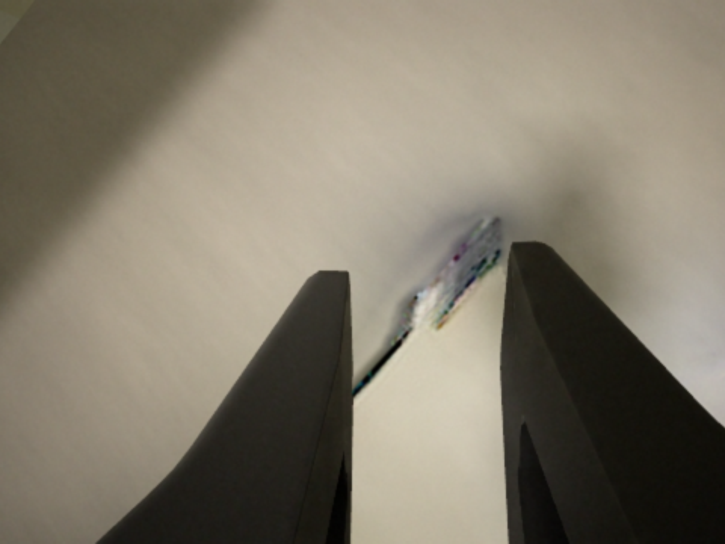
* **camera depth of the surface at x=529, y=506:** 8.3 centimeters.
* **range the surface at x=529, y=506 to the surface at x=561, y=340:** 1.9 centimeters.
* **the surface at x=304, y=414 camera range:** 6.7 centimeters.
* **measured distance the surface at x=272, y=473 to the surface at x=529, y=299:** 2.5 centimeters.
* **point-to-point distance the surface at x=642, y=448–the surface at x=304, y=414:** 2.0 centimeters.
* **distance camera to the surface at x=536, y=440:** 7.5 centimeters.
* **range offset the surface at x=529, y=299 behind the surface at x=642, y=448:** 2.1 centimeters.
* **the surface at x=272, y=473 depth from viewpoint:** 6.1 centimeters.
